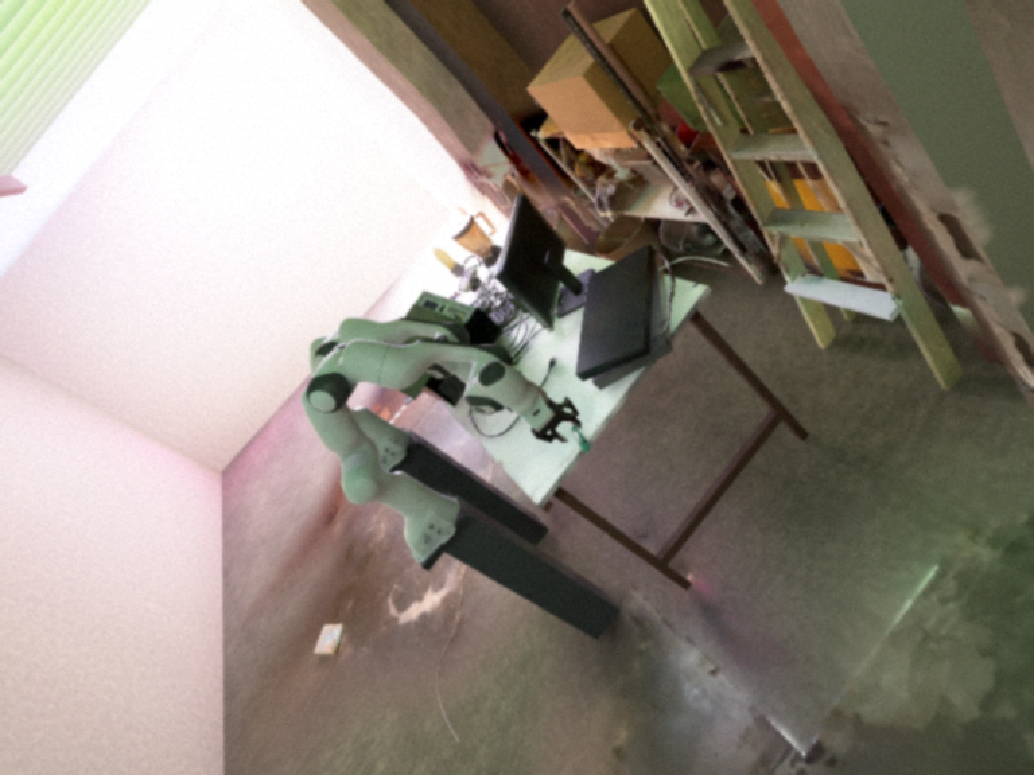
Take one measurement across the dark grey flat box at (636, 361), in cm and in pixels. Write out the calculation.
Actual span ≈ 25.4 cm
Edge pixels: (598, 388), (671, 337)
Apparent span = √((671 - 598)² + (388 - 337)²) = 89 px
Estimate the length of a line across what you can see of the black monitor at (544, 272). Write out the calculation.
Actual span ≈ 35.5 cm
Edge pixels: (507, 232), (577, 309)
Apparent span = √((577 - 507)² + (309 - 232)²) = 104 px
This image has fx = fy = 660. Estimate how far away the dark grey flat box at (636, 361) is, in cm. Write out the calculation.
Depth = focal length × actual span / apparent span = 660 × 25.4 / 89 = 188.4 cm
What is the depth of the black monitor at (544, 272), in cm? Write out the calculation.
Depth = focal length × actual span / apparent span = 660 × 35.5 / 104 = 225.3 cm
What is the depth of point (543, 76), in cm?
274.4
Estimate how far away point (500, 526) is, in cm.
220.4
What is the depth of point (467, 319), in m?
2.451
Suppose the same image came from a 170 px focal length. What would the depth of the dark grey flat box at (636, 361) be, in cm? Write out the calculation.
Depth = focal length × actual span / apparent span = 170 × 25.4 / 89 = 48.5 cm
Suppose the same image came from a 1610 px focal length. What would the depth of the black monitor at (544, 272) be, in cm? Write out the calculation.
Depth = focal length × actual span / apparent span = 1610 × 35.5 / 104 = 549.6 cm
